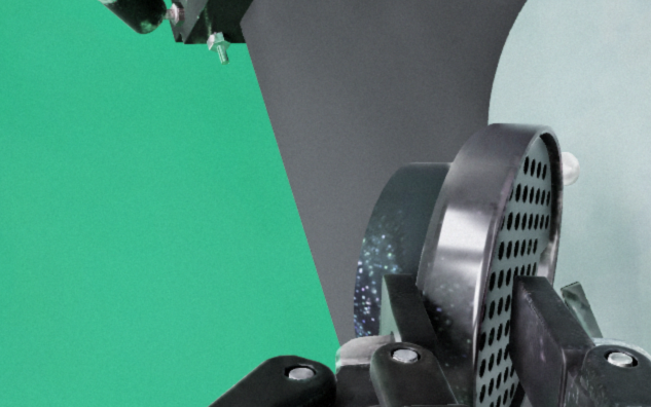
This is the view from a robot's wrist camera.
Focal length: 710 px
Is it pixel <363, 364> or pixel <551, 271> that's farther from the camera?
For pixel <363, 364> versus pixel <551, 271>, the deeper object is pixel <551, 271>.
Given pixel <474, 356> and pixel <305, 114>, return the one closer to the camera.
For pixel <474, 356> versus pixel <305, 114>, closer to the camera is pixel <474, 356>.
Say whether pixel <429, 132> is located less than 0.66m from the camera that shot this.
Yes
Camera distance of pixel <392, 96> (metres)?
The picture puts pixel <392, 96> at a depth of 0.400m.
